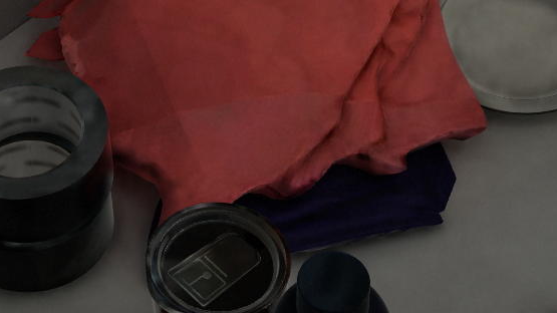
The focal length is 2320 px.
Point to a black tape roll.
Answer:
(20, 259)

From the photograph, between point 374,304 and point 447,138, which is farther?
point 447,138

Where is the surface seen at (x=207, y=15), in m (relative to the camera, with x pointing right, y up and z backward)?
(-0.051, 0.101, -1.660)

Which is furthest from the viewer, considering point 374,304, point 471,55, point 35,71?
point 471,55

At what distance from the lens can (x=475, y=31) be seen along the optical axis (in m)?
1.735

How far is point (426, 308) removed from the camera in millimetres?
1589

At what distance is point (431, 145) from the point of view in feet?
5.483

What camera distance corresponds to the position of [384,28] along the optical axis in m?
1.670

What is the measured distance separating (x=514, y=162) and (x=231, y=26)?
225mm

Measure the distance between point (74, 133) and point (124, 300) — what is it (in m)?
0.119

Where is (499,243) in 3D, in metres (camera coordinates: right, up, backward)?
(0.154, -0.061, -1.622)

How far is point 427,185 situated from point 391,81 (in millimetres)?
80

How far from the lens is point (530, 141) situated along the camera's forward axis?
1676 millimetres

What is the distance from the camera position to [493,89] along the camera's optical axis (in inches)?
66.88

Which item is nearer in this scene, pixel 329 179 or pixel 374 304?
pixel 374 304

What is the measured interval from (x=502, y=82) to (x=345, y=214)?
17.4cm

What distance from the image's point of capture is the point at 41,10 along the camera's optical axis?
170.5 cm

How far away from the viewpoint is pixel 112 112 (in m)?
1.643
